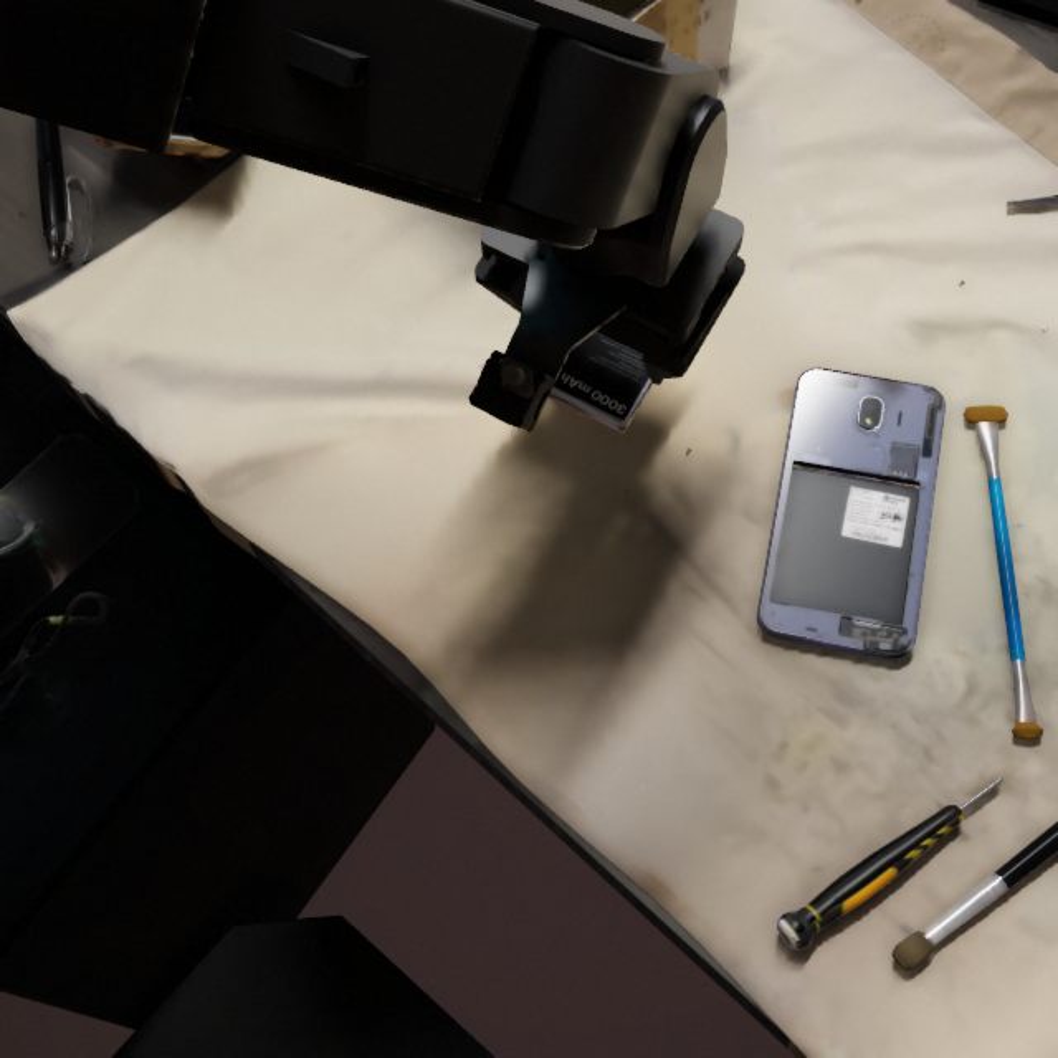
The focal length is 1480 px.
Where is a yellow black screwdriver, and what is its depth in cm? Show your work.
Pixel: (896, 855)
Edges: (783, 939), (955, 805)
Size in the image = √((955 - 783)² + (939 - 805)²) = 218 px
True size ≈ 10.4 cm
Depth = focal length · true size / size in the image = 1480 · 10.4 / 218 = 70.6 cm
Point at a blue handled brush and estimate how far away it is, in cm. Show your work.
Pixel: (984, 417)
Edges: (984, 405), (1035, 738)
Size in the image = √((1035 - 984)² + (738 - 405)²) = 337 px
True size ≈ 17.8 cm
Depth = focal length · true size / size in the image = 1480 · 17.8 / 337 = 78.2 cm
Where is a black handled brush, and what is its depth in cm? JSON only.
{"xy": [908, 951], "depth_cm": 66.8}
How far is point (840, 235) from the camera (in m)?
0.832
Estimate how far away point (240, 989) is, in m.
1.158
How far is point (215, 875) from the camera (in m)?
1.158
